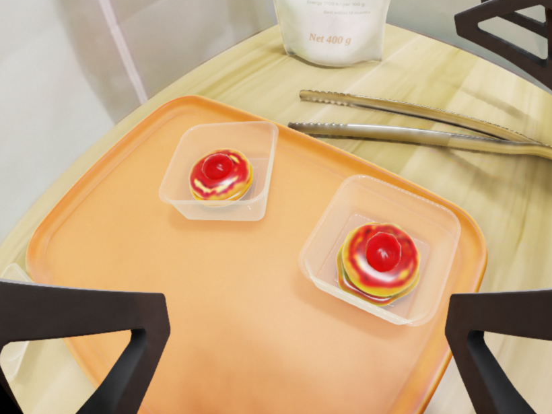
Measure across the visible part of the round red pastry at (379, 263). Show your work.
Physical span ≈ 4.4 cm
Opposite edges: (335, 262), (419, 265)
Span in the image = sqrt((419 - 335)^2 + (265 - 262)^2) = 84 px
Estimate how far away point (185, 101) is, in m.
0.247
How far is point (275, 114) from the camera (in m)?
0.244
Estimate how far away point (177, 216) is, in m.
0.188
